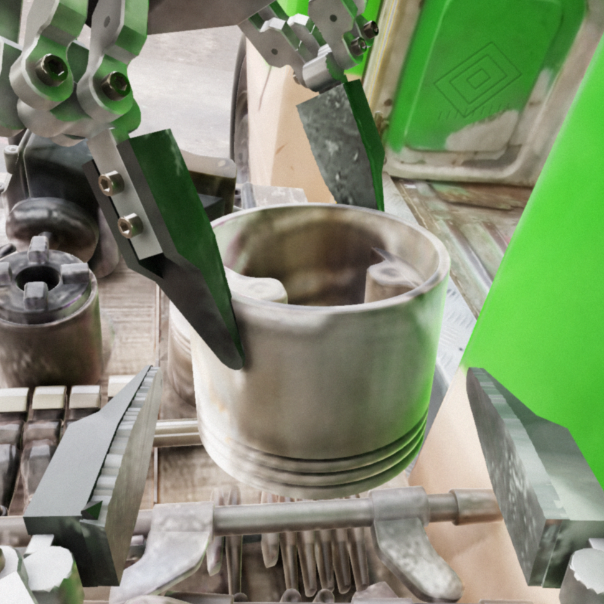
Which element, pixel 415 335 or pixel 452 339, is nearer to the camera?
pixel 415 335

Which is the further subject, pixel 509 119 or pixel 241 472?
pixel 509 119

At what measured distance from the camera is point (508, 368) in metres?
0.297

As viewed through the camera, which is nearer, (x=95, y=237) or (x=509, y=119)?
(x=95, y=237)

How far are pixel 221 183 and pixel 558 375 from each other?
27.2 centimetres

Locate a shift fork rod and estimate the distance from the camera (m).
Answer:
[402, 520], 0.282 m

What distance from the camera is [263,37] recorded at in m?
0.195

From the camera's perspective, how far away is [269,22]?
0.194m

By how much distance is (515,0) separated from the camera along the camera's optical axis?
0.766 m

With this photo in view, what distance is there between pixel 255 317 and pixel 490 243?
752mm

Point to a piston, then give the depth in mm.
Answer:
(308, 348), 142 mm

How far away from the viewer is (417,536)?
0.915ft

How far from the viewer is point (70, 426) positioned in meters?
0.131

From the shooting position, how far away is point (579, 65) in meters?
0.819

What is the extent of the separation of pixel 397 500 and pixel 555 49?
74.9cm

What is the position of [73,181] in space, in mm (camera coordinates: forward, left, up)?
(386, 150, 79)

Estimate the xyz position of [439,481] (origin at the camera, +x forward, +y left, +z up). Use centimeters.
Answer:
(36.8, -8.6, -11.2)

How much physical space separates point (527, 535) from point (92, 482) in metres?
0.088

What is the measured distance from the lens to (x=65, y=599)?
0.105 metres
